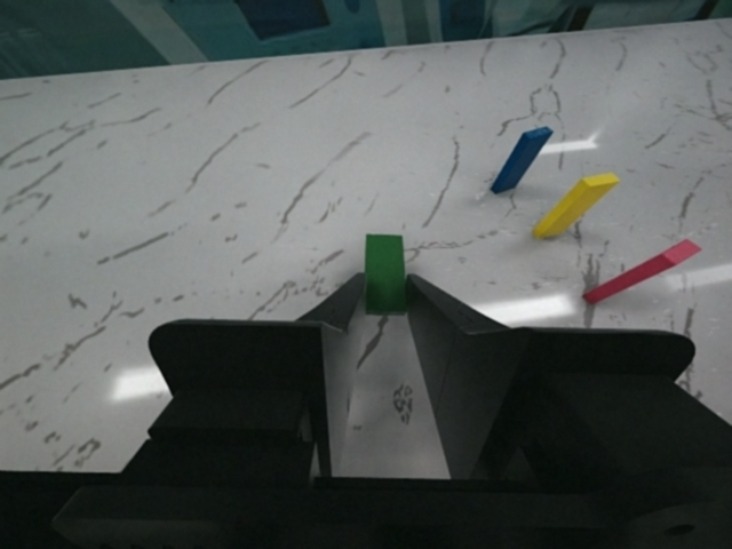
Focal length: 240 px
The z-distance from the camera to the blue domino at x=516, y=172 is 17.0 cm.
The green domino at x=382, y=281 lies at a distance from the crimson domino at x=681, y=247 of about 13.1 cm.
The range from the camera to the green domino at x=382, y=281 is 11.6 cm.
